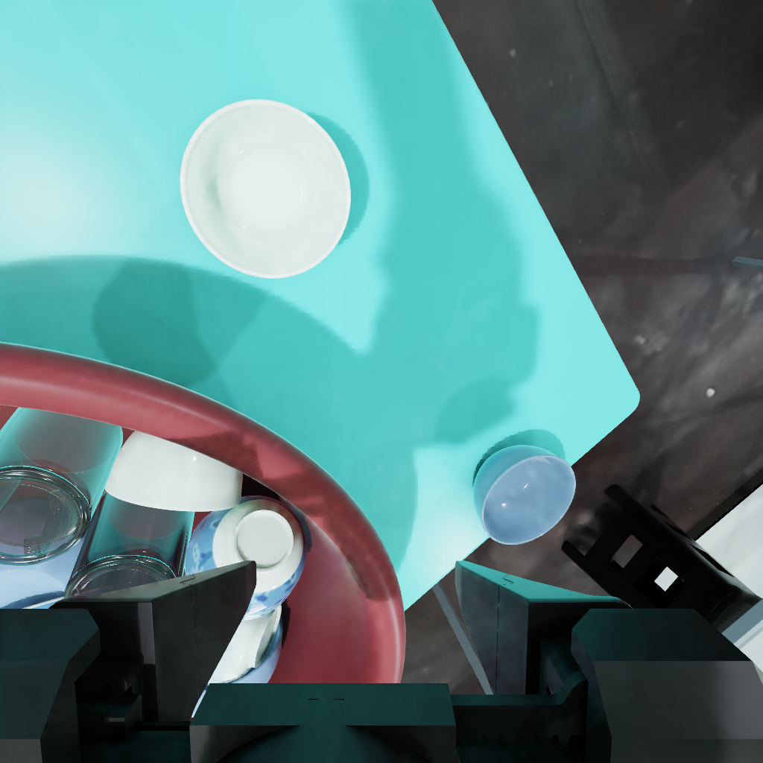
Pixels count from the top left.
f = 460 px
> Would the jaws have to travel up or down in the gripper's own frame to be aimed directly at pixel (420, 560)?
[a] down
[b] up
a
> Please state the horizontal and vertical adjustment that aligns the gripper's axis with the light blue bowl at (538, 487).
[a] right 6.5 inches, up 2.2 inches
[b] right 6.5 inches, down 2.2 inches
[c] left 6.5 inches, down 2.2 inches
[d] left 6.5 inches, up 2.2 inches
b
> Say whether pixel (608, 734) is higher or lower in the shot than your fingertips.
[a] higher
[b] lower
b
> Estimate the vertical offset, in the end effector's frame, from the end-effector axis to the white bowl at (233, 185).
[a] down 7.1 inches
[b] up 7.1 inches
b
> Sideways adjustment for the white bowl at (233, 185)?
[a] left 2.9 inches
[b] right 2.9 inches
a
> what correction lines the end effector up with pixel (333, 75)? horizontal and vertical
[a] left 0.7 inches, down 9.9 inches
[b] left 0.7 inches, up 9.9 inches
b
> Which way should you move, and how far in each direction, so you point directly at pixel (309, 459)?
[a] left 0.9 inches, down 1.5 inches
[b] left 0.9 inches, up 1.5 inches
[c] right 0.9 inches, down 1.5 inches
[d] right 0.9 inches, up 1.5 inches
b
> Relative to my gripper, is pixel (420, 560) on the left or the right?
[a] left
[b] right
b
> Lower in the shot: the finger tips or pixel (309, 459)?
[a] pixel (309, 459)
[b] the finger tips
b
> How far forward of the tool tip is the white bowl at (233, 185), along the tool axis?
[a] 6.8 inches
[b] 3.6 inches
b
